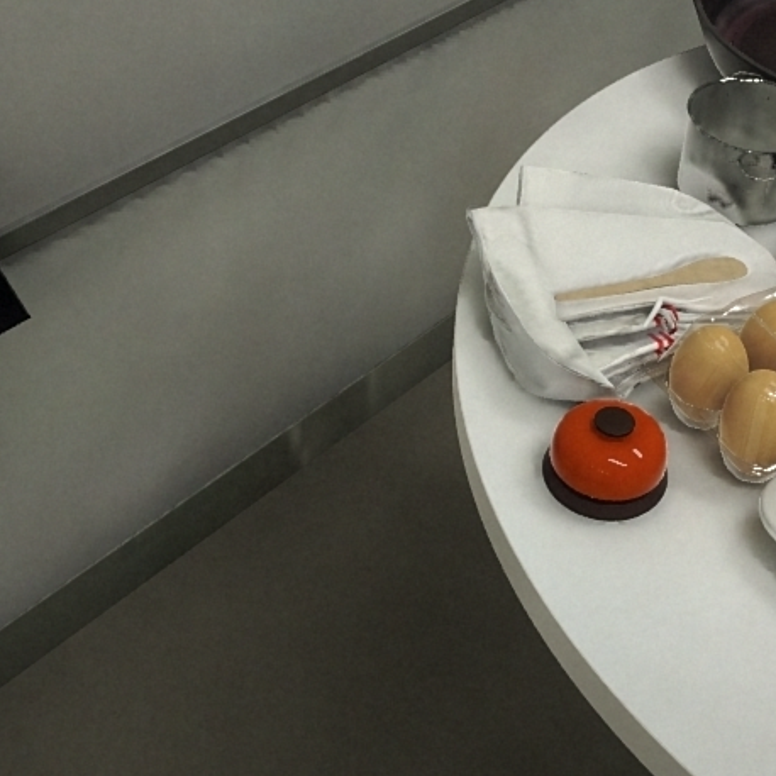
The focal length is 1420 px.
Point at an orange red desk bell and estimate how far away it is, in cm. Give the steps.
Position in the image: (631, 451)
Edges: (542, 460), (667, 460)
Span in pixels = 667 - 542 = 125 px
Real span: about 7.2 cm
Depth = focal length * real span / span in pixels = 1420 * 7.2 / 125 = 81.8 cm
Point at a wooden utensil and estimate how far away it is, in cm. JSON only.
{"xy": [692, 273], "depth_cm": 91.1}
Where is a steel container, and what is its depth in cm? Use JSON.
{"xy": [754, 163], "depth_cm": 96.2}
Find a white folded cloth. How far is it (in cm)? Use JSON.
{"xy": [575, 338], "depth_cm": 85.2}
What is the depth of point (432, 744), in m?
1.494
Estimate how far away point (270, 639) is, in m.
1.579
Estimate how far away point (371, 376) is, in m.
1.801
